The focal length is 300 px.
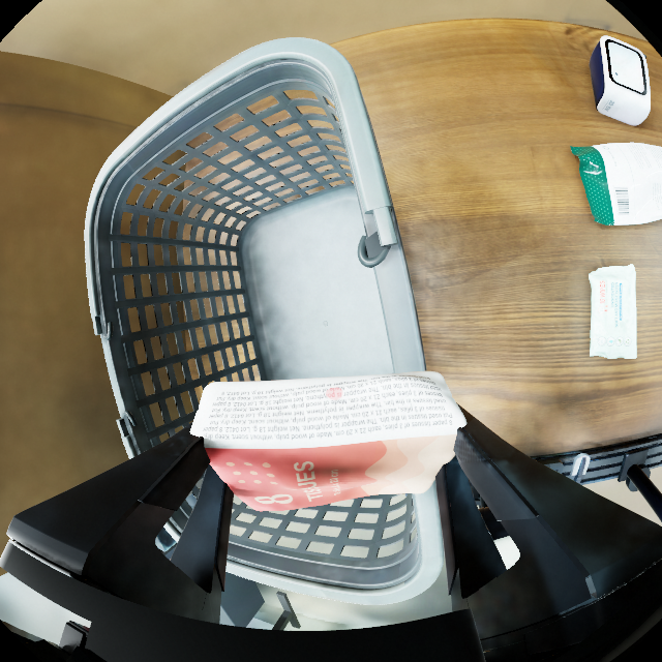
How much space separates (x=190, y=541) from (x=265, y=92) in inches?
10.50

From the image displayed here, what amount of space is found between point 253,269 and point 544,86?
0.560 metres

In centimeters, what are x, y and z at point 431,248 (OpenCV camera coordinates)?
(13.6, -11.1, 38.4)

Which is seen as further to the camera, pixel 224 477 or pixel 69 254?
pixel 69 254

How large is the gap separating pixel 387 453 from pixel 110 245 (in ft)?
1.083

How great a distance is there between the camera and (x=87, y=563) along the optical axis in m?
0.023

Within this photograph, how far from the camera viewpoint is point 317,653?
0.018m

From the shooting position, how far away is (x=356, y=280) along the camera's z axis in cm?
40.1

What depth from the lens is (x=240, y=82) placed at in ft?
0.525

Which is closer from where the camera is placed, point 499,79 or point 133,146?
point 133,146

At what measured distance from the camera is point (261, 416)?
0.072m

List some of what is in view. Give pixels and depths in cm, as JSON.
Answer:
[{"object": "grey plastic basket", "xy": [328, 293], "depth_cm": 41.8}, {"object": "green white bag", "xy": [612, 168], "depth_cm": 24.2}, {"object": "wipes pack", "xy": [611, 337], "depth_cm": 28.4}, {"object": "small red white box", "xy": [283, 470], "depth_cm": 7.7}]

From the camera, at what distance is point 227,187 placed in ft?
1.582

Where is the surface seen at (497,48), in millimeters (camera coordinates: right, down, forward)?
(269, -458, 281)

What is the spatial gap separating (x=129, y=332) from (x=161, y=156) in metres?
0.180

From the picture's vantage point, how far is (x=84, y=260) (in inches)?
13.74

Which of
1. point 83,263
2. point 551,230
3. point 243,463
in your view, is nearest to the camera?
point 243,463

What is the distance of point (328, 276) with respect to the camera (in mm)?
414
